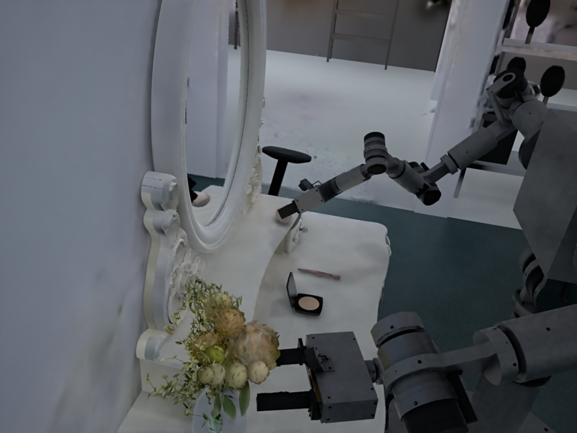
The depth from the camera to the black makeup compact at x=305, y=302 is 115.4 centimeters.
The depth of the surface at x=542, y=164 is 96.8 centimeters.
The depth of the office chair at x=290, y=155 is 216.3 centimeters.
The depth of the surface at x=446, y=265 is 278.9 centimeters.
